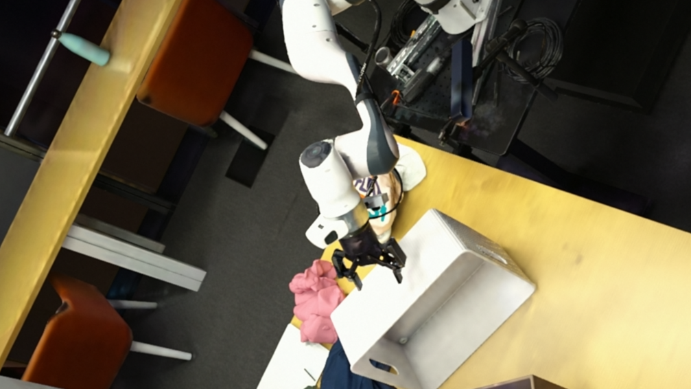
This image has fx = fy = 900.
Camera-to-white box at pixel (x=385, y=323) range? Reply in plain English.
From where the picture was taken, the white box at pixel (x=385, y=323) is about 1.95 meters away.
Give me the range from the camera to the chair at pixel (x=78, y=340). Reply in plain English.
From the viewpoint of this photo, the chair at pixel (x=78, y=340) is 3.53 meters away.
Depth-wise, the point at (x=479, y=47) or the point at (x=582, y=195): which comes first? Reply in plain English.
When the point at (x=479, y=47) and the point at (x=582, y=195) are compared by distance to the camera, the closer is the point at (x=479, y=47).
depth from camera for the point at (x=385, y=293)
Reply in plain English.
Measured from the camera, the point at (x=385, y=293) is 1.98 meters away.
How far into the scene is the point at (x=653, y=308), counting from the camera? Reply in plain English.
The camera's distance to the point at (x=653, y=308) comes out to 1.85 meters.
